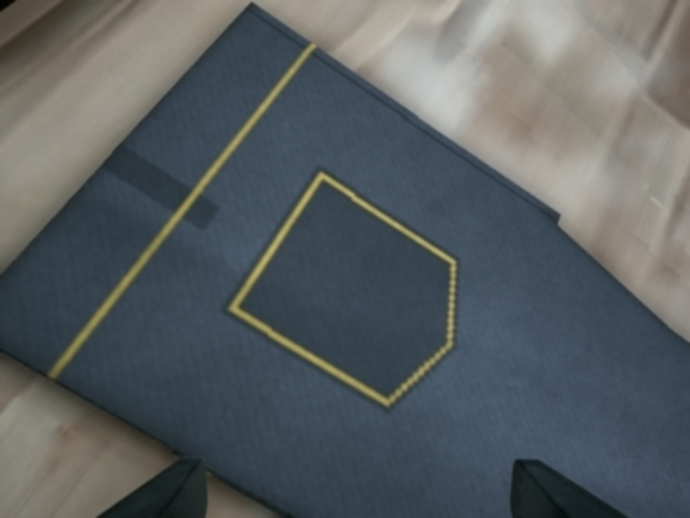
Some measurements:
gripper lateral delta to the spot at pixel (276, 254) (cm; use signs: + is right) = -2.6
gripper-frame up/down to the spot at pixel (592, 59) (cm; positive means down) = -10.9
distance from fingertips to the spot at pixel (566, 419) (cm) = 13.0
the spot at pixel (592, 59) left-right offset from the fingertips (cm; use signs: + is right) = 13.1
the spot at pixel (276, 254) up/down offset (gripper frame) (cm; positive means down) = -2.2
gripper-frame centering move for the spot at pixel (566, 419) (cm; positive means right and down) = [8.3, 4.3]
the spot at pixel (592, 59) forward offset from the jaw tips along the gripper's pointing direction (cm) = 19.4
